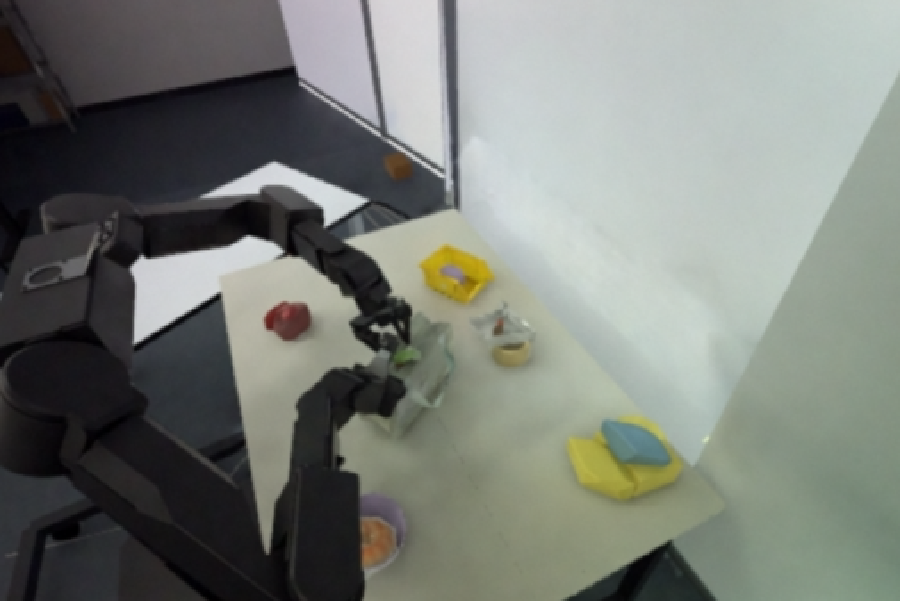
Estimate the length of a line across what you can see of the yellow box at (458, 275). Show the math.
Physical span ≈ 17.7 cm
Edge pixels: (436, 250), (475, 295)
Span in pixels = √((475 − 436)² + (295 − 250)²) = 60 px
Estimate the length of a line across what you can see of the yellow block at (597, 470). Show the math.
Physical span ≈ 8.2 cm
Edge pixels: (589, 488), (609, 449)
Span in pixels = √((609 − 589)² + (488 − 449)²) = 44 px
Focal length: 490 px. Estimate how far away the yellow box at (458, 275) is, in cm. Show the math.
Distance from the camera = focal length × physical span / span in pixels = 490 × 17.7 / 60 = 144.6 cm
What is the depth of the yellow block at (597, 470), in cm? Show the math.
Distance from the camera = focal length × physical span / span in pixels = 490 × 8.2 / 44 = 91.3 cm
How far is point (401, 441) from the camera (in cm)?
103.4
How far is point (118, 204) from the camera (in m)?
0.852
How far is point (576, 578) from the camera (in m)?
0.821
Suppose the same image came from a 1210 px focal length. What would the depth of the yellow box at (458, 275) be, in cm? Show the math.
Distance from the camera = focal length × physical span / span in pixels = 1210 × 17.7 / 60 = 356.9 cm
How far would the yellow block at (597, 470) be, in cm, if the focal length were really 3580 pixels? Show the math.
Distance from the camera = focal length × physical span / span in pixels = 3580 × 8.2 / 44 = 667.2 cm
